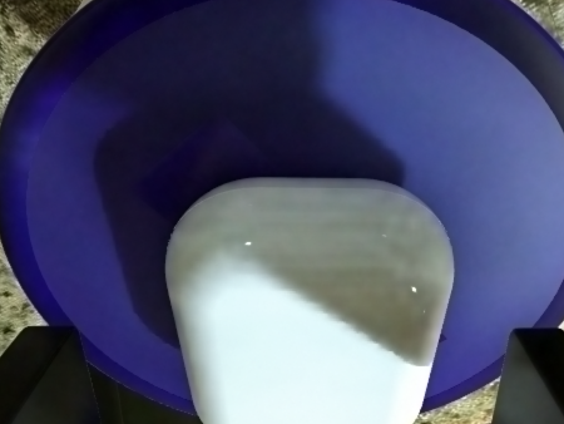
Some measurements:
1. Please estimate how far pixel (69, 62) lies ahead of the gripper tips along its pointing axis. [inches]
0.4 in
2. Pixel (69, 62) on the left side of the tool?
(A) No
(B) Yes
B
